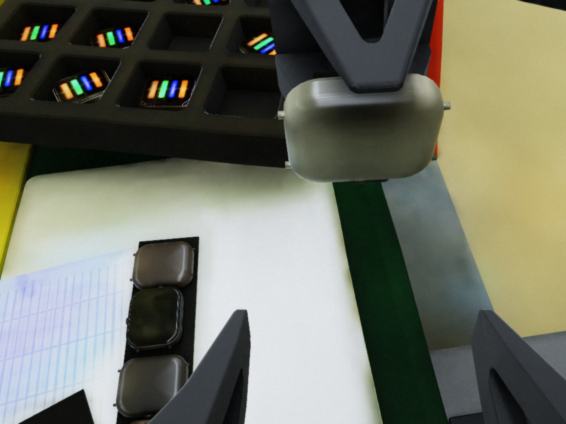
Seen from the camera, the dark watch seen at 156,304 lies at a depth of 0.392 meters.
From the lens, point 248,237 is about 0.441 meters away.
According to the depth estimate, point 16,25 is 0.521 meters from the camera.
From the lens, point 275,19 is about 0.204 meters away.
